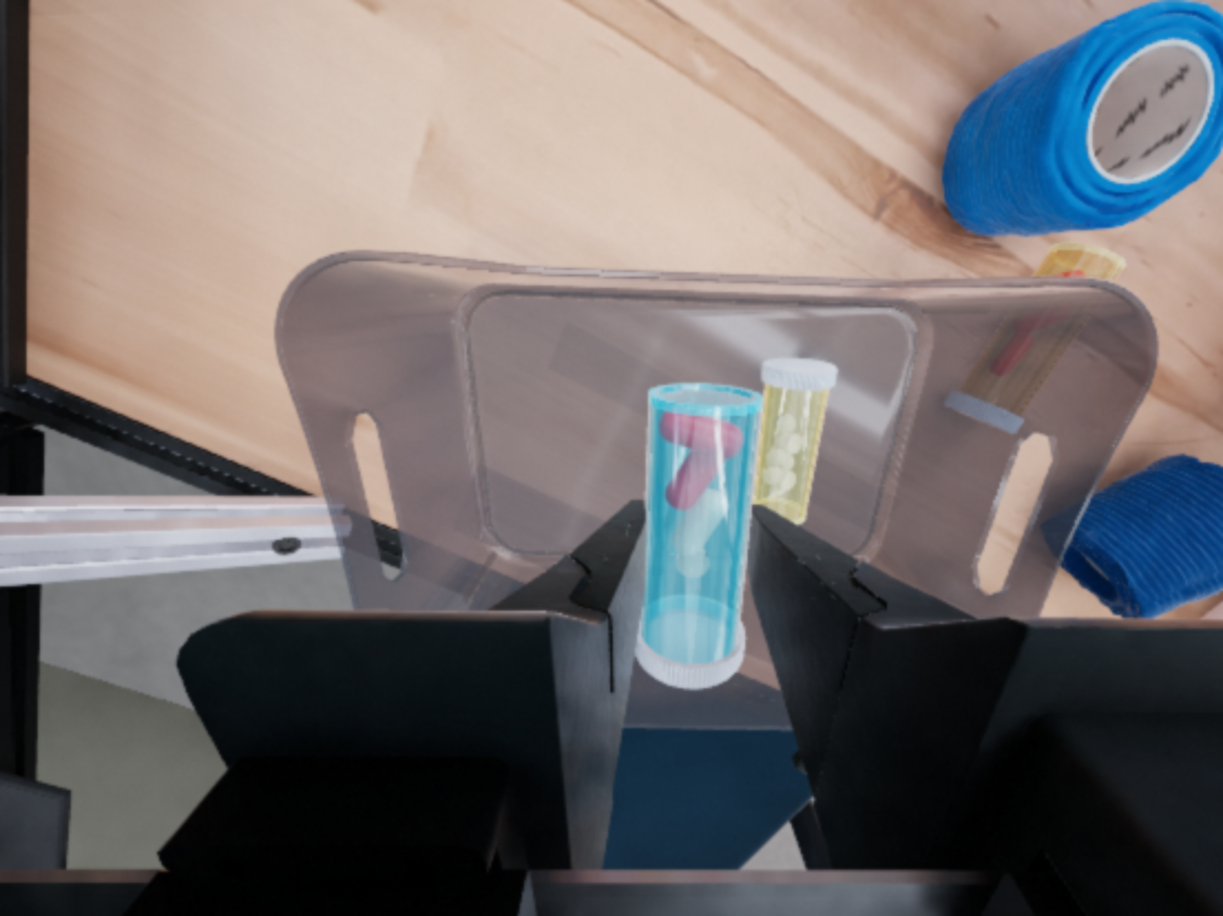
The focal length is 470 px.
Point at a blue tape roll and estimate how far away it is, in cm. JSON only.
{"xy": [1126, 89], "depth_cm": 12.8}
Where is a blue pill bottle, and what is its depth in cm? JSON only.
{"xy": [719, 461], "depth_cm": 8.5}
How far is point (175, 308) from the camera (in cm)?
17.8
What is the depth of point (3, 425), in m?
0.19
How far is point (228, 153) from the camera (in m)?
0.16
